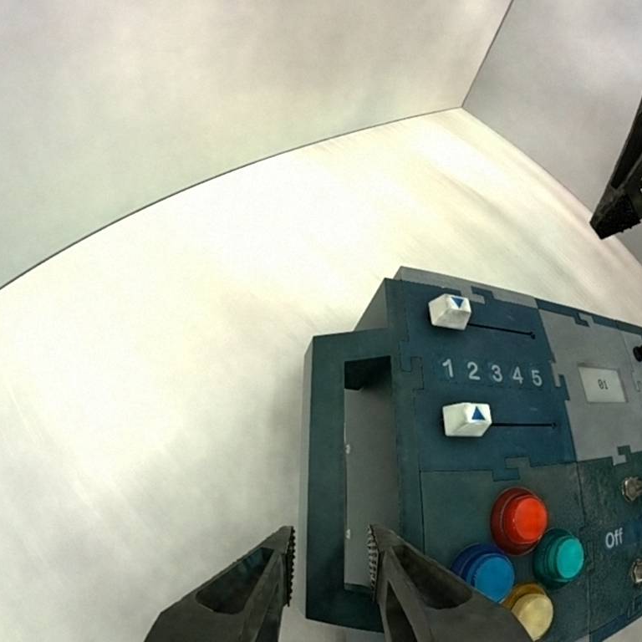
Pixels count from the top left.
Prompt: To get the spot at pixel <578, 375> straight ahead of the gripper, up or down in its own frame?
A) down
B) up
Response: B

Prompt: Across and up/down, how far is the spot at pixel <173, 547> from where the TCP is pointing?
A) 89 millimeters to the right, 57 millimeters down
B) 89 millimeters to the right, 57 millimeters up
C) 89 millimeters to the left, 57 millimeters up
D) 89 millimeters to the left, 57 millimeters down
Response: D

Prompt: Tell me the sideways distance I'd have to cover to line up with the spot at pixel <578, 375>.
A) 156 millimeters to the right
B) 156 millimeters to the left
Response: A

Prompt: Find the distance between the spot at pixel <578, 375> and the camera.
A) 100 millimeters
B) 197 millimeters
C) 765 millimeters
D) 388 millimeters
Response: B

